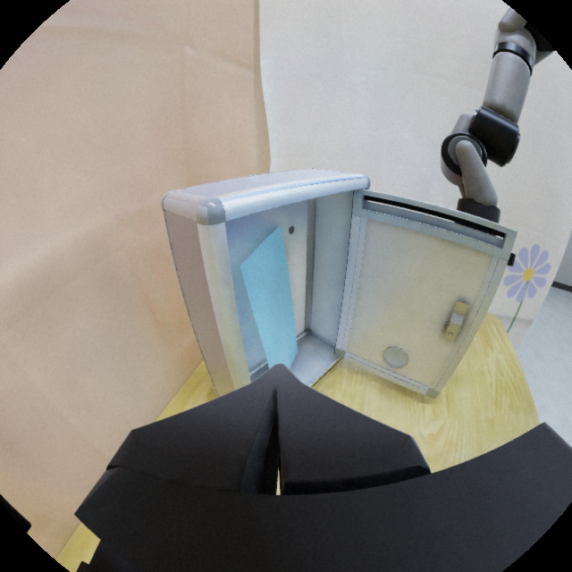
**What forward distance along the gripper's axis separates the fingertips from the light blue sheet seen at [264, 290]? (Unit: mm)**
151 mm.

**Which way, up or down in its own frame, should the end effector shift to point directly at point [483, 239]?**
Up.

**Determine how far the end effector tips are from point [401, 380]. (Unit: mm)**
278 mm.

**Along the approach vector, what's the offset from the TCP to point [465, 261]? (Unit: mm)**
106 mm.

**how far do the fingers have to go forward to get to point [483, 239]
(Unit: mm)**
93 mm.

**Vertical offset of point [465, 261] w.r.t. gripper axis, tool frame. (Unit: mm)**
39 mm up.

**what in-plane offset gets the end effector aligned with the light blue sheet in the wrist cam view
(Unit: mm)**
18 mm left / 1 mm up.

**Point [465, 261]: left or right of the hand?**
Right.

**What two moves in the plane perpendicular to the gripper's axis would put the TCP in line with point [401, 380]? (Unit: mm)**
165 mm right / 137 mm down.

